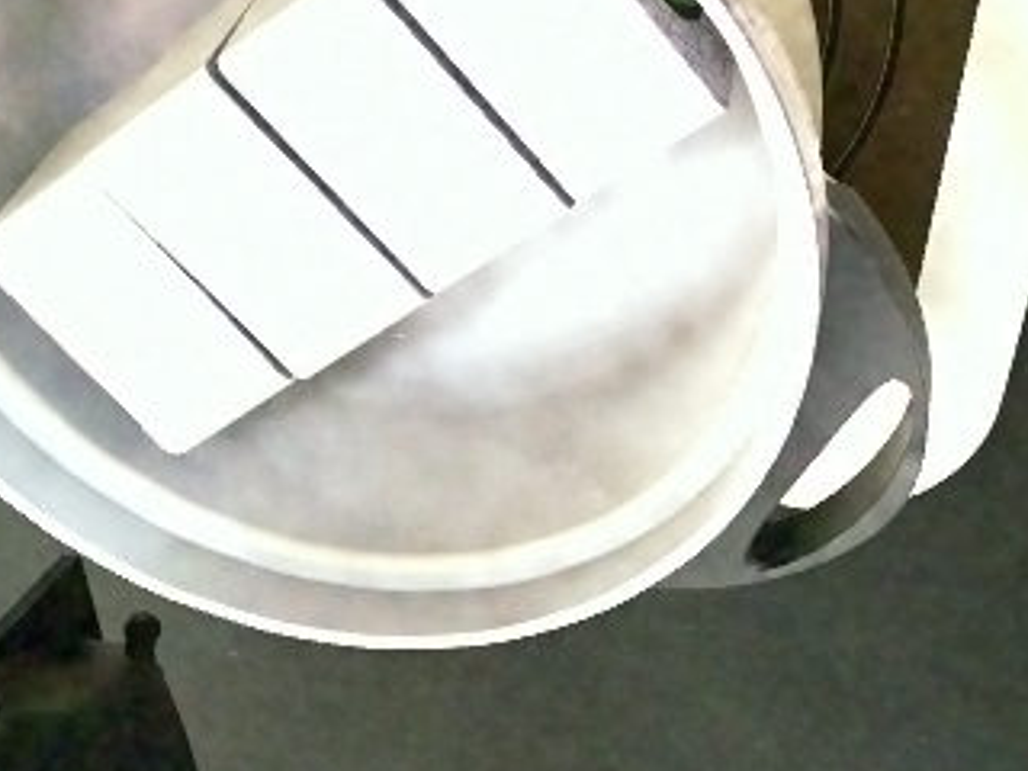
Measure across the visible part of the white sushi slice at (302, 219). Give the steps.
True span ≈ 4.2 cm
Edge pixels: (170, 50), (386, 327)
Span in pixels = √((386 - 170)² + (327 - 50)²) = 351 px
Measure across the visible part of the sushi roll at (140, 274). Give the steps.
True span ≈ 4.2 cm
Edge pixels: (54, 145), (237, 419)
Span in pixels = √((237 - 54)² + (419 - 145)²) = 329 px
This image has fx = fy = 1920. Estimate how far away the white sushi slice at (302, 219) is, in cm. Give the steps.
Depth = focal length · true span / span in pixels = 1920 · 4.2 / 351 = 23.0 cm
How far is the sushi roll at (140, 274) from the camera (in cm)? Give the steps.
Depth = focal length · true span / span in pixels = 1920 · 4.2 / 329 = 24.5 cm
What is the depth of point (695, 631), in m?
0.353
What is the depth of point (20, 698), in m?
0.082
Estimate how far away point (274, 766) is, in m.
0.392
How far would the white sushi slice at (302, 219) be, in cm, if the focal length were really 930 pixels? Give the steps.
Depth = focal length · true span / span in pixels = 930 · 4.2 / 351 = 11.1 cm
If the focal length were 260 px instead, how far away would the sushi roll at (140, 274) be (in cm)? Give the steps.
Depth = focal length · true span / span in pixels = 260 · 4.2 / 329 = 3.3 cm
